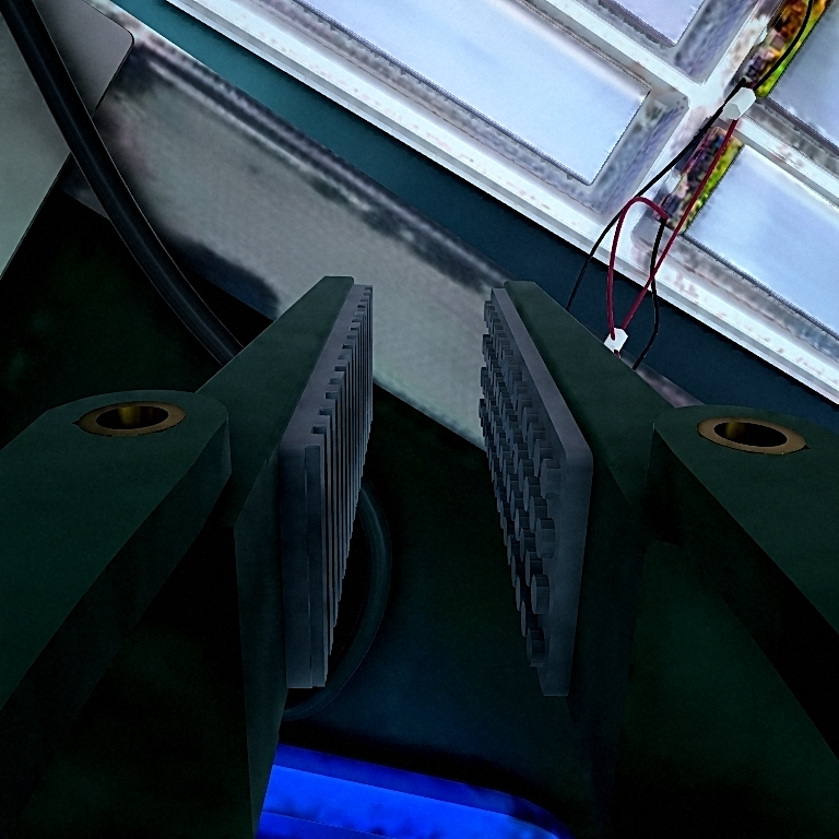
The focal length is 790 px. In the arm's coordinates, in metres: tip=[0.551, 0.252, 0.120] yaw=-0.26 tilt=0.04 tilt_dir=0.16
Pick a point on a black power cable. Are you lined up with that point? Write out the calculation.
Black power cable: pixel (36, 40)
Spot straight below the gripper: (413, 277)
Gap right in the picture ≈ -0.081 m
Gap up in the picture ≈ 0.050 m
Picture right, in the arm's axes = (cos(yaw), sin(yaw)) = (cos(-0.26), sin(-0.26)) = (0.966, -0.257)
Picture up, in the arm's axes = (-sin(yaw), cos(yaw)) = (0.257, 0.966)
Move = gap right × picture right + gap up × picture up = -0.081 × (0.966, -0.257) + 0.050 × (0.257, 0.966) = (-0.065, 0.069) m
Target = tip + move = (0.551, 0.252) + (-0.065, 0.069) = (0.486, 0.321) m
Distance to move = √((-0.065)² + 0.069²) = 0.095 m
Lined up (within 0.02 m)? 0.095 ≥ 0.02, so no
